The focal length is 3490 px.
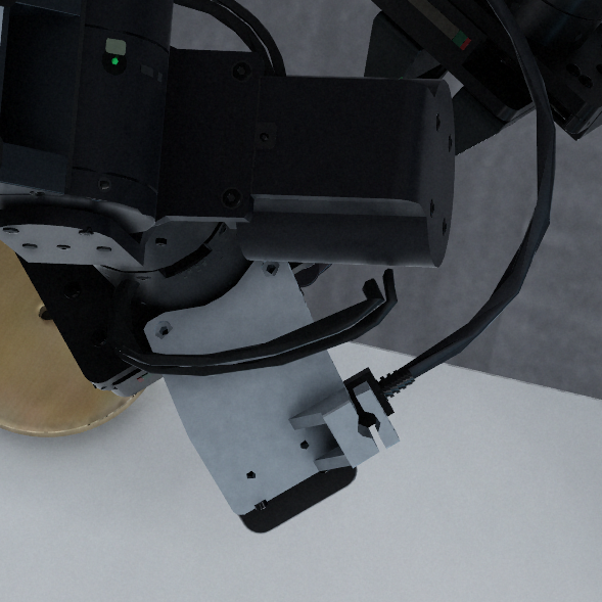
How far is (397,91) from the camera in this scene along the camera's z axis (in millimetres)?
1014

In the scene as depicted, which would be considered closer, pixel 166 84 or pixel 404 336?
pixel 166 84

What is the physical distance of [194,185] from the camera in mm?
1019

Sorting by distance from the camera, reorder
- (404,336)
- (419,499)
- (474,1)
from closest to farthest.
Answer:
(474,1) < (419,499) < (404,336)

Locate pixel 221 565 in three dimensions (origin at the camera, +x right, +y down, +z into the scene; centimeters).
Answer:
(-3.0, 9.8, 129.4)

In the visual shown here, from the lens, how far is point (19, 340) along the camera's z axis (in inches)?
51.10

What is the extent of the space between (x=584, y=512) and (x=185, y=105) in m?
0.337

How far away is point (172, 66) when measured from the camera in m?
1.027

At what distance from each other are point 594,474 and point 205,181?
33.0cm

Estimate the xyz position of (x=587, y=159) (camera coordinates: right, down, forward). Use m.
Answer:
(0.169, -0.083, 2.061)

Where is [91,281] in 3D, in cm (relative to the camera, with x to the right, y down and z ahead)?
(-6.9, -0.6, 114.8)

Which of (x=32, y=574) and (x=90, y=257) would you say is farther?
(x=32, y=574)

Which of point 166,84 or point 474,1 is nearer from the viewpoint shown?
point 166,84

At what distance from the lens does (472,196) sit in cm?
205.7

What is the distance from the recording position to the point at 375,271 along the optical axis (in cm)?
204.8

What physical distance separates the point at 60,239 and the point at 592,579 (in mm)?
369

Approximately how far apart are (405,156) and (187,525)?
321mm

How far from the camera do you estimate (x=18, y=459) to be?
51.23 inches

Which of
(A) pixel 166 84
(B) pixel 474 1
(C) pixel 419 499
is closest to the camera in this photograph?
(A) pixel 166 84

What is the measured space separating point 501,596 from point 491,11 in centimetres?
22.2

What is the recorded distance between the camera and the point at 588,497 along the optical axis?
4.265 ft

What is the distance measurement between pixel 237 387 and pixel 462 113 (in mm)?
164

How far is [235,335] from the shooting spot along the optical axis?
112.6 centimetres
